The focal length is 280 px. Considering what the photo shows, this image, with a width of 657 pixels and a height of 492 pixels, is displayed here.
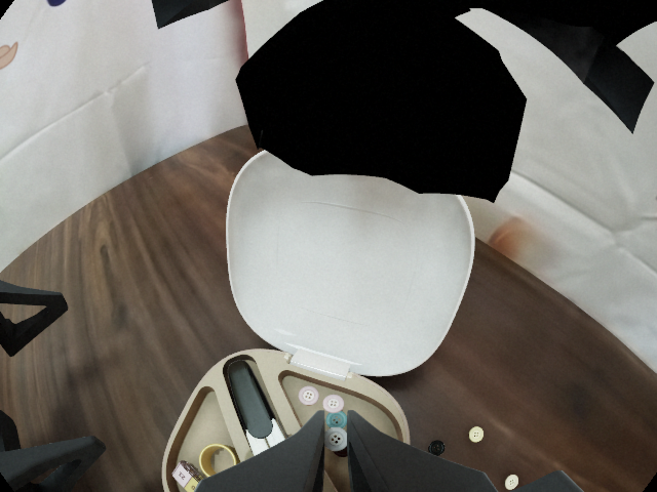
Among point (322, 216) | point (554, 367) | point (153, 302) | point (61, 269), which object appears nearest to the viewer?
point (322, 216)

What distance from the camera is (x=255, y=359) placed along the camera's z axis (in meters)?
0.138

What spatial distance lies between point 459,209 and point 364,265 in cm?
5.5

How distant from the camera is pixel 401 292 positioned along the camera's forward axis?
0.134 m

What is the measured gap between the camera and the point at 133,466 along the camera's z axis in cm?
11.2

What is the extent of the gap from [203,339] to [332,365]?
0.359 feet

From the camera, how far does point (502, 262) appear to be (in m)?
0.237

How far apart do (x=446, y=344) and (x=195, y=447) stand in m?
0.180

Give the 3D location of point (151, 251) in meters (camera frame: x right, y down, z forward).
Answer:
(-0.192, 0.006, 0.256)

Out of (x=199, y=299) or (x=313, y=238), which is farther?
(x=199, y=299)

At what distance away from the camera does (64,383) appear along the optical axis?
143mm

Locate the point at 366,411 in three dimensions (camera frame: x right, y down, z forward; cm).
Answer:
(2.0, 8.7, 12.6)

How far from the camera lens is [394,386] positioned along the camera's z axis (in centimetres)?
16.5

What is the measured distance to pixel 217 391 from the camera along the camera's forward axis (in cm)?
12.4

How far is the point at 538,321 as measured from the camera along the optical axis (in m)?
0.188

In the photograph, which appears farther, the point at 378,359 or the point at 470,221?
the point at 378,359

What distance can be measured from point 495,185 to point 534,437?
0.731ft
